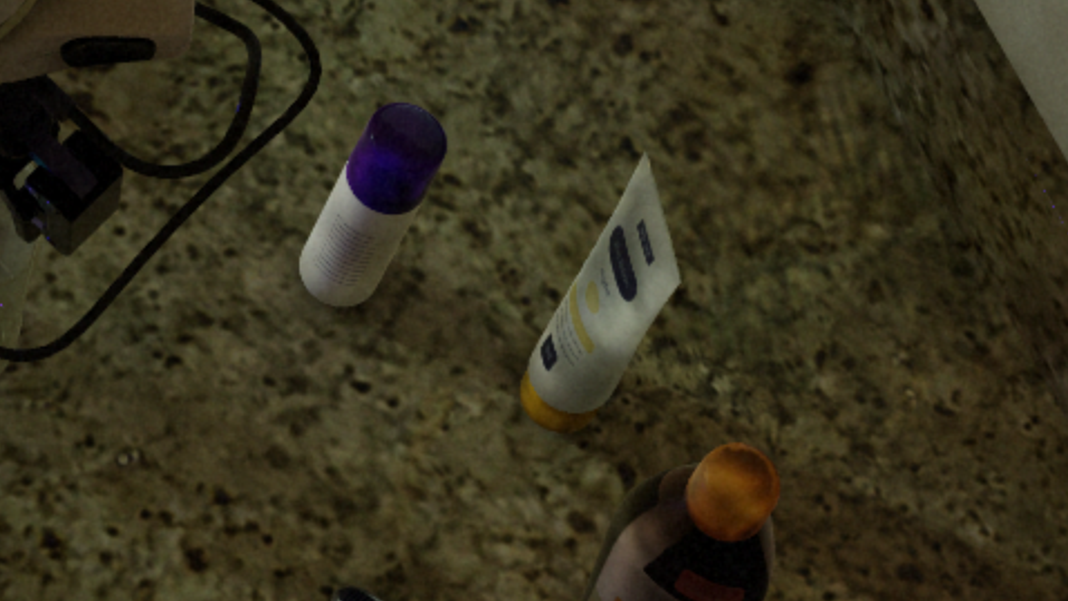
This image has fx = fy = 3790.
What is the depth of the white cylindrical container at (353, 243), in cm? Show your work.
Actual size ≈ 3.4 cm
Edge pixels: (315, 224), (388, 261)
Size in the image = √((388 - 315)² + (261 - 224)²) = 82 px
Depth = focal length × actual size / size in the image = 3790 × 3.4 / 82 = 157.1 cm
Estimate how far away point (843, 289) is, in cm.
167.9
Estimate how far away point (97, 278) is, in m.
1.594
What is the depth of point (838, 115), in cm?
171.8
